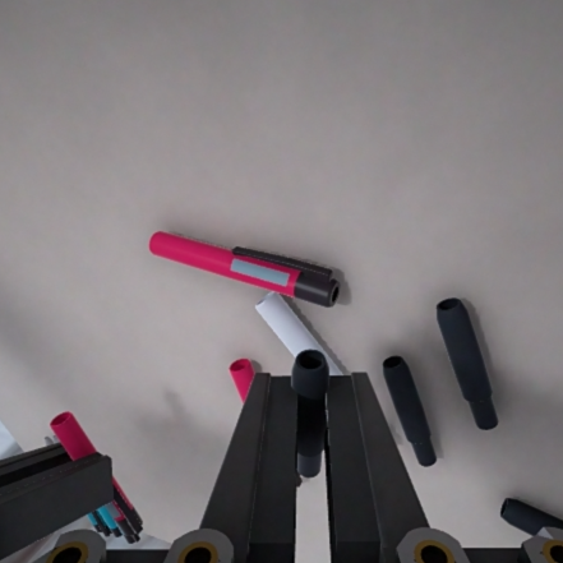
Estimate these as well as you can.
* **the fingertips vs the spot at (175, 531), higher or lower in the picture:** higher
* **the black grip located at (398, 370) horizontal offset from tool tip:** right 0.032 metres
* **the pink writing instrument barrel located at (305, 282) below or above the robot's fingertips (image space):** above
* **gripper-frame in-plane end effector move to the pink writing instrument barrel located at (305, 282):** left 0.001 metres and up 0.023 metres
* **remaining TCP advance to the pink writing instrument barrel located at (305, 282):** 0.044 metres
